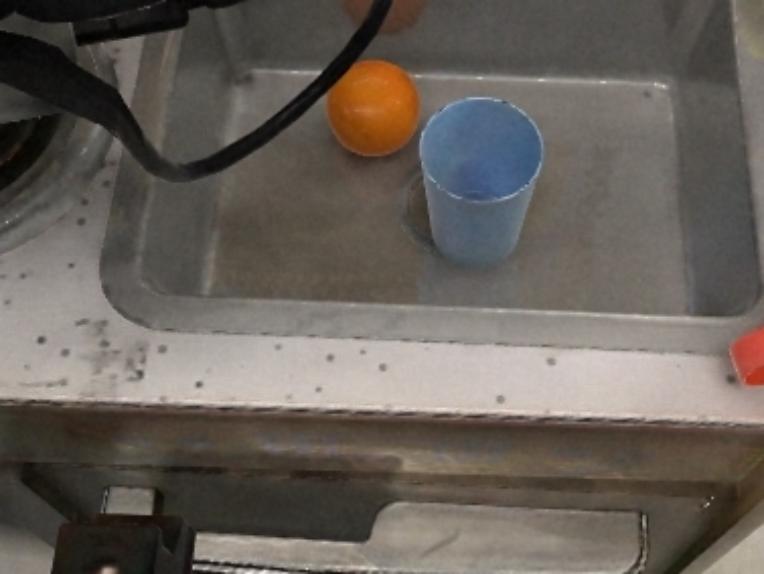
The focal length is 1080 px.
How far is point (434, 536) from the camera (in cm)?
47.9
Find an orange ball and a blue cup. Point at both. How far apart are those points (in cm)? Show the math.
Orange ball: pixel (375, 116), depth ≈ 46.5 cm
Blue cup: pixel (493, 142), depth ≈ 45.4 cm
Difference in the image plane ≈ 5.1 cm
Depth difference = 46.5 - 45.4 = 1.1 cm
Distance = sqrt(difference in the image plane^2 + depth difference^2) = sqrt(5.1^2 + 1.1^2) = 5.2 cm
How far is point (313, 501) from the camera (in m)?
0.501
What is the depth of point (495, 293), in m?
0.464
